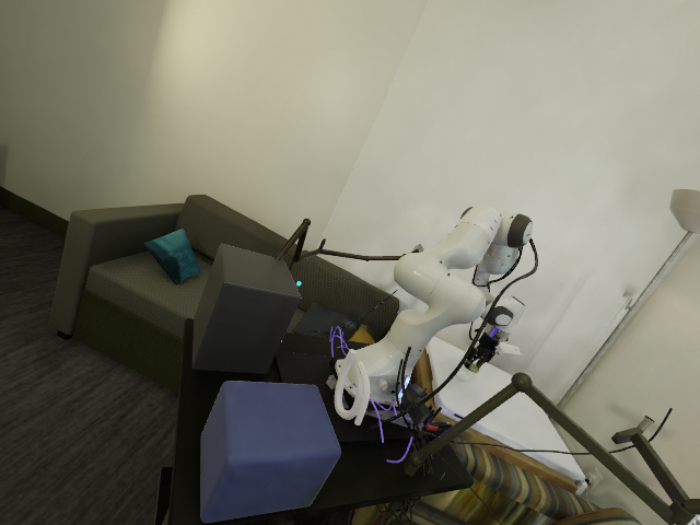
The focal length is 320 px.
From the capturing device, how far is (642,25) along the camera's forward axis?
58.59 inches

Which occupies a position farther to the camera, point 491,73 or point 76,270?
point 491,73

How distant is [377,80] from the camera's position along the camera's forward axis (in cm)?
171.7

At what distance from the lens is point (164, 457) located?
1274 mm

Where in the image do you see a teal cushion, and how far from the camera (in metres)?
[162,248], 1.548 metres

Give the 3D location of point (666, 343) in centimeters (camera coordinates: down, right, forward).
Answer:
(39.7, 154.3, 156.2)

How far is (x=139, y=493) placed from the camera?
3.717 feet

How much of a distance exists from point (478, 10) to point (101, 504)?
2.55m

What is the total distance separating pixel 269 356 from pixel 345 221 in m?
1.20

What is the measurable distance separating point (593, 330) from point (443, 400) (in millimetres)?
1215

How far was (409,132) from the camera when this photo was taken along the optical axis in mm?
1749

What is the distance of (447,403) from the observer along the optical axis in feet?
4.06

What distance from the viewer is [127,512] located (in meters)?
1.07

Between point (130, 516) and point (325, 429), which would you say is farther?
point (130, 516)

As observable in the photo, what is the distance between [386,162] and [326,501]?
1584mm

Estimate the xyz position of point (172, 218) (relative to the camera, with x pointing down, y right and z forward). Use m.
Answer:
(-0.252, -1.009, 1.820)

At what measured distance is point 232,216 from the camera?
6.086ft

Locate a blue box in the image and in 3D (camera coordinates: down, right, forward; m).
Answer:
(267, 450), at (0.292, -0.129, 0.499)
